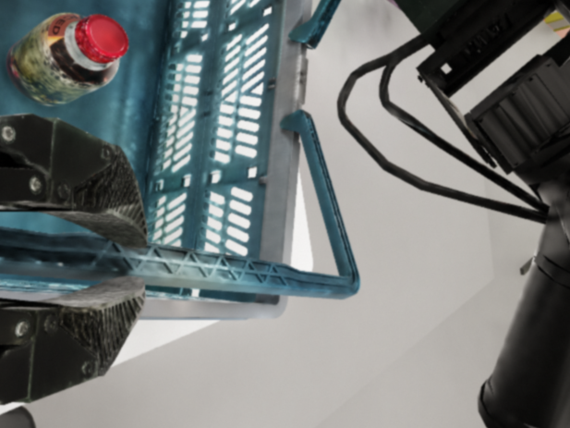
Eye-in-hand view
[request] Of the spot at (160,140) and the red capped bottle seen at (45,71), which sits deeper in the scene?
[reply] spot at (160,140)
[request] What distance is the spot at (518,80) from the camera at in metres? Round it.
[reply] 0.26
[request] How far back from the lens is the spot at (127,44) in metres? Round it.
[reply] 0.41
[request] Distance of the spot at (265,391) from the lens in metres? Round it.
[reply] 1.75
